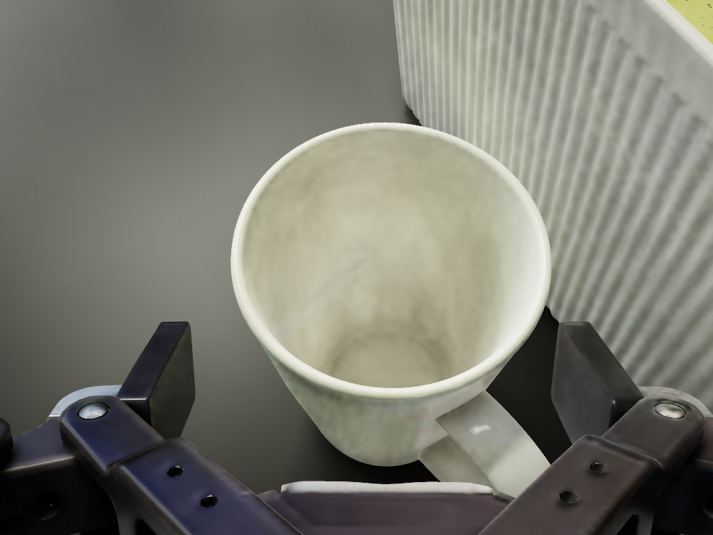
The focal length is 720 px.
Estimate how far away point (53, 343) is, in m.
0.294
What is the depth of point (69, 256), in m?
0.315
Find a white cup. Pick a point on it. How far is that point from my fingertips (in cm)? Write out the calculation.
Where the fingertips would meet: pixel (373, 331), depth ≈ 18.5 cm
White cup: pixel (391, 246), depth ≈ 24.9 cm
Ahead = object depth - fingertip depth = 24.9 - 18.5 = 6.4 cm
Right of the fingertips ≈ 0.8 cm
Down from the fingertips ≈ -2.4 cm
Straight-line distance = √(ahead² + right² + down²) = √(6.4² + 0.8² + (-2.4)²) = 6.9 cm
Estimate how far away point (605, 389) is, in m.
0.139
